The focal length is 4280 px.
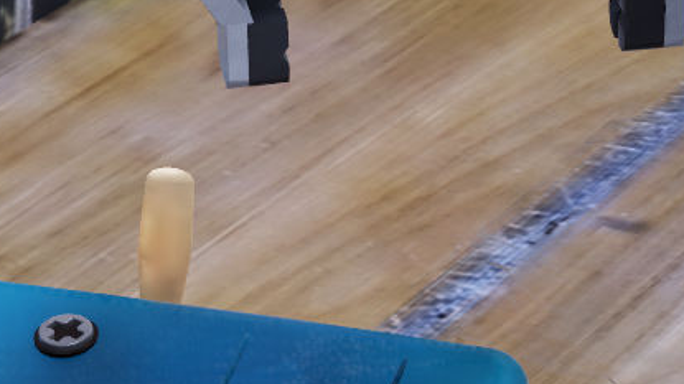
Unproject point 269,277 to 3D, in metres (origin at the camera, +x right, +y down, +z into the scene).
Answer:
(-0.026, 0.031, 1.523)

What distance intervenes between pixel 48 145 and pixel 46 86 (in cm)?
5.6

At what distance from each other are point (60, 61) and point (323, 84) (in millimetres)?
107

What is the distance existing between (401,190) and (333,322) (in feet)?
0.365

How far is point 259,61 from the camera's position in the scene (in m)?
0.981

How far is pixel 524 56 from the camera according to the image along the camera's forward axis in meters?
1.703

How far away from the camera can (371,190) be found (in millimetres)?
1590

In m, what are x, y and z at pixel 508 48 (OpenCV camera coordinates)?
(0.066, -0.057, 1.711)

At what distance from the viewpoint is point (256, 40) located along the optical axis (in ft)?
3.209

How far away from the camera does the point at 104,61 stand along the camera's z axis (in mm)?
1698

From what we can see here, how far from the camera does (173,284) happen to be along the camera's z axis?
119.5 centimetres

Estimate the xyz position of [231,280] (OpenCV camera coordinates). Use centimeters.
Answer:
(-3.9, 3.2, 152.1)

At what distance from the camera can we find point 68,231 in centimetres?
155.7

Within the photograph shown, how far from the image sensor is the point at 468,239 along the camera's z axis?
5.091 ft

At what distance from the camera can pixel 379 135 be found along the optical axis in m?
1.634
